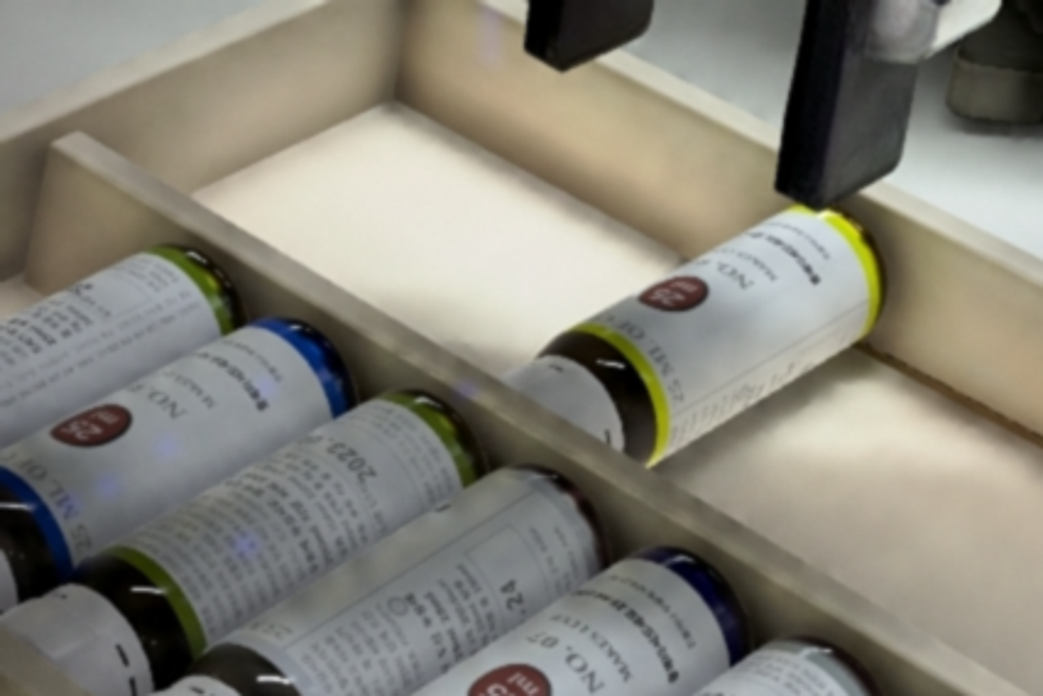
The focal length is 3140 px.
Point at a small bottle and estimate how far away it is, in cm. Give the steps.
Location: (743, 310)
Edge pixels: (683, 266), (761, 396)
Size in the image = √((761 - 683)² + (396 - 266)²) = 152 px
Real size ≈ 2.3 cm
Distance = focal length · real size / size in the image = 3140 · 2.3 / 152 = 47.5 cm
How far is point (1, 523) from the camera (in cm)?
41.2
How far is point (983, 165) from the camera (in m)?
0.56
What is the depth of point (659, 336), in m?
0.46
